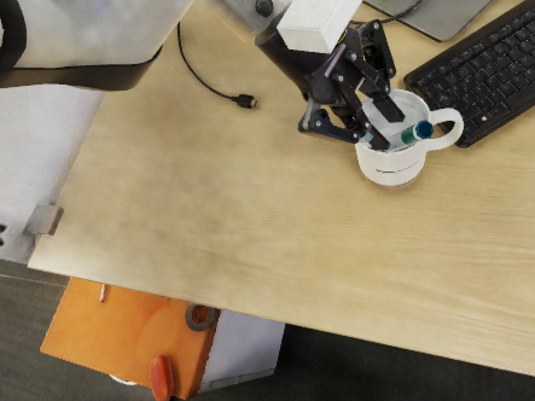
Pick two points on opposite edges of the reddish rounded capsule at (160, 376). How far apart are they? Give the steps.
Real size: about 8.2 cm
Edges: (158, 355), (164, 400)
Size in the image = sqrt((164 - 158)^2 + (400 - 355)^2) = 45 px
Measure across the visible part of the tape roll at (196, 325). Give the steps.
Real size: about 6.9 cm
Edges: (184, 315), (217, 322)
Size in the image = sqrt((217 - 184)^2 + (322 - 315)^2) = 34 px
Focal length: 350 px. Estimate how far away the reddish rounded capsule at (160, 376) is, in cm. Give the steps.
Depth = focal length * real size / size in the image = 350 * 8.2 / 45 = 63.8 cm
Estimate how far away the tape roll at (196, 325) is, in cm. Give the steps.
Depth = focal length * real size / size in the image = 350 * 6.9 / 34 = 71.0 cm
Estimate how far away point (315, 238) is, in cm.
48.1
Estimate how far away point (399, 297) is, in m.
0.428
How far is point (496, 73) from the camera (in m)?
0.484
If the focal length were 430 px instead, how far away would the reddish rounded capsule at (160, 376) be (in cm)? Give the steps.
Depth = focal length * real size / size in the image = 430 * 8.2 / 45 = 78.4 cm
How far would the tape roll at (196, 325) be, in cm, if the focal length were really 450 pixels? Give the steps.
Depth = focal length * real size / size in the image = 450 * 6.9 / 34 = 91.3 cm
